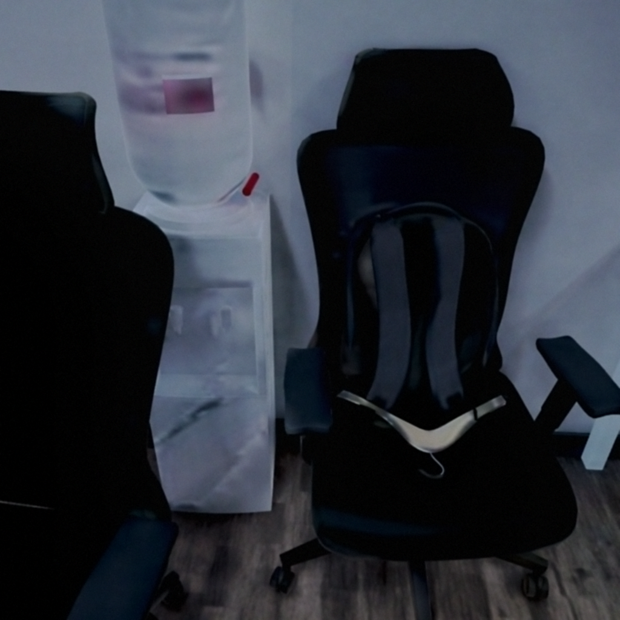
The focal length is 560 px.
Question: For this image, determine the depth of the black backpack at pixel (x=436, y=338). No need to be exact.
Answer: 1.19 m

Question: Compare the point at (x=38, y=141) with the light wooden clothes hanger at pixel (x=407, y=431): which one is closer to the camera?
Answer: the point at (x=38, y=141)

Question: What's the distance to the point at (x=445, y=176) from the camera position? No need to be exact.
Answer: 1.21 m

Question: Who is nearer to the camera, the point at (x=8, y=420) or the point at (x=236, y=576)?
Answer: the point at (x=8, y=420)

Question: Looking at this photo, what's the depth of the point at (x=487, y=34)? No need to be exact.
Answer: 1.16 m

Question: What's the range from the camera to the point at (x=56, y=64)? No need to be exact.
Answer: 1.23 m

Question: Estimate how far the black backpack at pixel (x=436, y=338) lies from the light wooden clothes hanger at pixel (x=407, y=431) in the physical scene. No need to be exact.
Answer: 0.20 m

